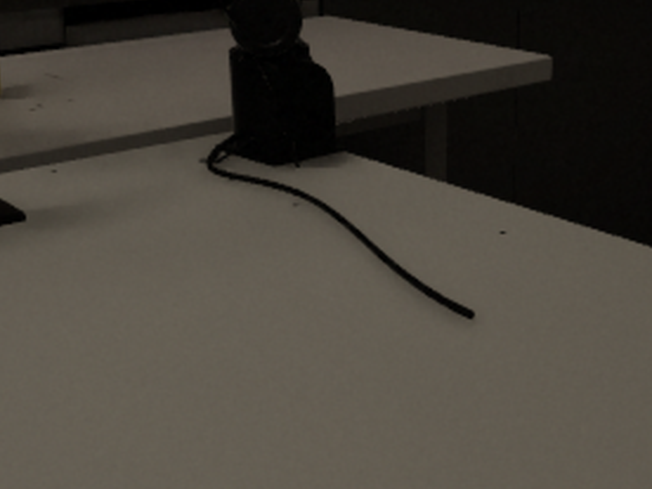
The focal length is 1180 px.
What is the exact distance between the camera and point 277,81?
100.6cm

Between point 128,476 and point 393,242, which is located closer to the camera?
point 128,476

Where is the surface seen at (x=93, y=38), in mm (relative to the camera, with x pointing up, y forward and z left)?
(283, 1626, 319)

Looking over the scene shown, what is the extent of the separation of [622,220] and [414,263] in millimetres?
1818

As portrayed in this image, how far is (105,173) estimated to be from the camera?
1009 mm

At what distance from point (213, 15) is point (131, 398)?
1.21 metres

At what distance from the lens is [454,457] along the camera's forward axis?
0.55m

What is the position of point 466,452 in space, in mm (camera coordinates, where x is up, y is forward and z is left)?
(-95, 550, -65)

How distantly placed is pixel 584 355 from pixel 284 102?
0.44m

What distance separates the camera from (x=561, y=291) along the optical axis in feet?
2.42

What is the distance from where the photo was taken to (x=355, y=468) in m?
0.54

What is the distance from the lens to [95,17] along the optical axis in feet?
5.43

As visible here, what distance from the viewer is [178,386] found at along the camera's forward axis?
622mm

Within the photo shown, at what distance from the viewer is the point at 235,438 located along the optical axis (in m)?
0.57

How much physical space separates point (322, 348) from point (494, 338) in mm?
98

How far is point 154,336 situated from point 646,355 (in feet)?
0.90

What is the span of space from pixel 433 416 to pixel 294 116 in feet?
1.57

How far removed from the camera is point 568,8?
7.324 feet

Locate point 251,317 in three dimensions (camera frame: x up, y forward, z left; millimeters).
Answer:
(-43, 706, 44)
